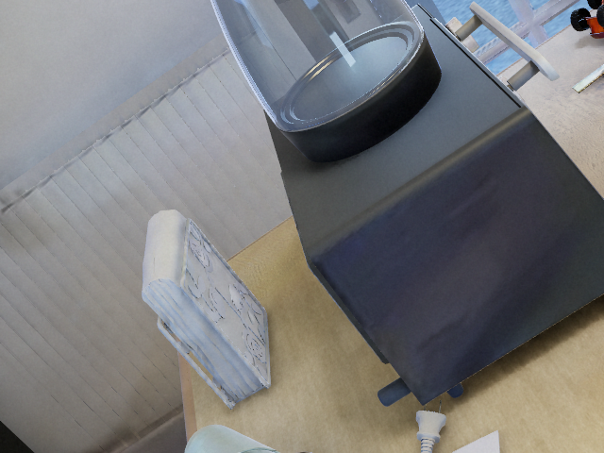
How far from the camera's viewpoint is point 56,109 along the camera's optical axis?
7.334ft

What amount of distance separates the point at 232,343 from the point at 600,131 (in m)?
0.449

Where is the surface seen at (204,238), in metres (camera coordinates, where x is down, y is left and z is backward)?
(0.013, 0.110, -1.120)

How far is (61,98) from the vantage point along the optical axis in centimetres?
222.8

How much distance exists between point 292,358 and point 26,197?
1395mm

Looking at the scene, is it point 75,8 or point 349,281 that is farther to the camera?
point 75,8

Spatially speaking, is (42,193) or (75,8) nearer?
(75,8)

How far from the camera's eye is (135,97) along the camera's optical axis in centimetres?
223.9

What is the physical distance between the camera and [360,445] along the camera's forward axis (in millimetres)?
897

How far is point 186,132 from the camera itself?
2.300 m

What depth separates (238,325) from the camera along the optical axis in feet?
3.518

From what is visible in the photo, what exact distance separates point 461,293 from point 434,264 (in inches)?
1.48

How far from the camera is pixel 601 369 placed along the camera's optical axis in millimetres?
798

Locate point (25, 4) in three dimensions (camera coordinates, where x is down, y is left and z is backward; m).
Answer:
(-0.475, 0.592, -2.132)

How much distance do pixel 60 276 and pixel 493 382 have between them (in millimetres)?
1705

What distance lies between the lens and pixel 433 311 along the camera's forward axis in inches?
31.96

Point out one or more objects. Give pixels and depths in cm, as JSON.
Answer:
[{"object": "toaster oven", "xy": [437, 289], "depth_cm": 80.3}]

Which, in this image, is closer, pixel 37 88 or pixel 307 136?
pixel 307 136
